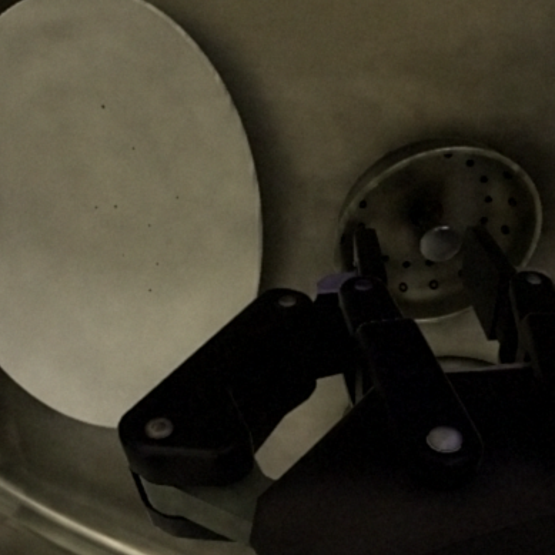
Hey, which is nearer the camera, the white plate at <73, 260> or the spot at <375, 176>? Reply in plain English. Of the white plate at <73, 260> and the spot at <375, 176>, the lower depth value goes to the spot at <375, 176>.
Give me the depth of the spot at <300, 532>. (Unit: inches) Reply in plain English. Along the camera's viewing axis, the spot at <300, 532> is 3 inches out.
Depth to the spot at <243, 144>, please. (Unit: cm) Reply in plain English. The camera sees the spot at <243, 144> at a depth of 20 centimeters.
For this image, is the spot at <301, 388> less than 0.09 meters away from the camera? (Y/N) N
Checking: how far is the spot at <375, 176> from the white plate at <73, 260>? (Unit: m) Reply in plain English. Measured in 3D, the distance from the spot at <375, 176> to the white plate at <73, 260> is 0.19 meters.
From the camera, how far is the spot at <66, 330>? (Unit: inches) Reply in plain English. The range from the camera to the spot at <66, 330> is 11 inches.
